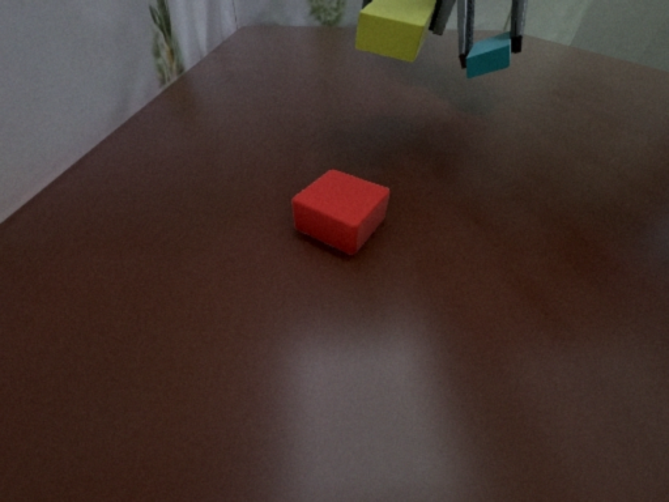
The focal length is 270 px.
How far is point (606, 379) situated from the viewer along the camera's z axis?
2.87 inches

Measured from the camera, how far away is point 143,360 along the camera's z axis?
7.4 centimetres

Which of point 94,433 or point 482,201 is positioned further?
point 482,201

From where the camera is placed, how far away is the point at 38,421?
0.207 feet

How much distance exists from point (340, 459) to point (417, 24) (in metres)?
0.153

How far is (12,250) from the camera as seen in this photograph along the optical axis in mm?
101

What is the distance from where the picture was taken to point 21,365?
0.072m

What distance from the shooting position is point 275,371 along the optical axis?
0.072 metres

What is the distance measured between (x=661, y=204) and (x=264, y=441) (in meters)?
0.204

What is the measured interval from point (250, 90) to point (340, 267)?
0.227 meters

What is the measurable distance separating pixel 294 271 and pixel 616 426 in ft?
0.315

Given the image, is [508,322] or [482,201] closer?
[508,322]

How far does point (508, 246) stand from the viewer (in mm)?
109

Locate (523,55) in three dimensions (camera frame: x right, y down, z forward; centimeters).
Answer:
(28.4, -29.4, 40.1)

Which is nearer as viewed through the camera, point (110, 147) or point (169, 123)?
point (110, 147)

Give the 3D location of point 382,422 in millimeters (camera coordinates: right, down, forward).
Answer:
(12, 42, 65)

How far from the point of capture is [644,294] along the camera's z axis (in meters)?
0.094
